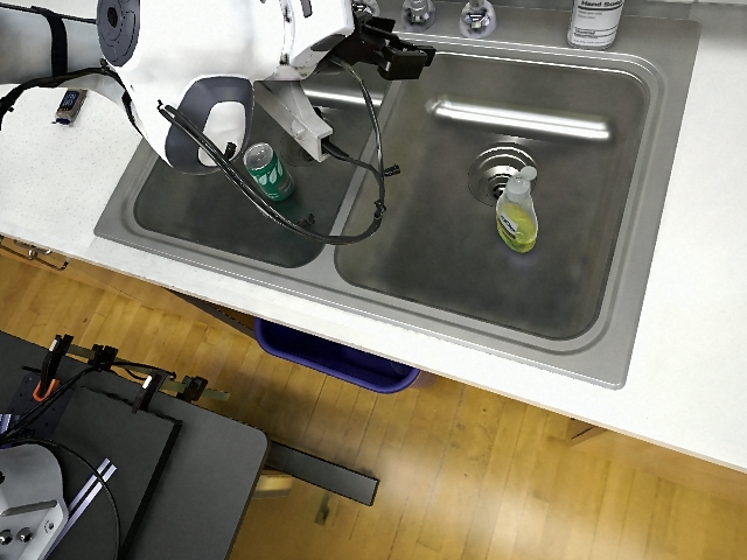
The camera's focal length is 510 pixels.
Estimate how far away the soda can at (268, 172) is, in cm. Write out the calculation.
Physical span ≈ 11.0 cm
Edge pixels: (251, 145), (285, 197)
Apparent span = sqrt((285 - 251)^2 + (197 - 145)^2) = 62 px
Depth = focal length * physical span / apparent span = 510 * 11.0 / 62 = 90.5 cm
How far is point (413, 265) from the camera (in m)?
0.842
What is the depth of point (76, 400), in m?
0.781
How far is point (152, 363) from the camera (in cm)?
173.2
